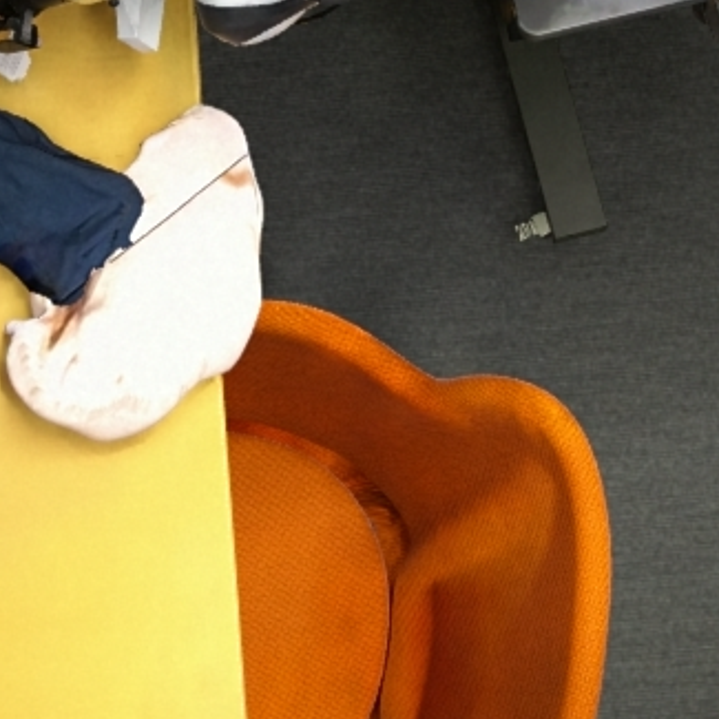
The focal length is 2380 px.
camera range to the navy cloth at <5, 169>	7.3 ft
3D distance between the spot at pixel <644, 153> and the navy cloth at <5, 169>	3.5 ft
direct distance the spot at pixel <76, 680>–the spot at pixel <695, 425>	3.5 ft
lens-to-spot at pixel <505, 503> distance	7.5 ft
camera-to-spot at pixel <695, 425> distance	9.7 ft
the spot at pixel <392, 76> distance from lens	10.1 ft
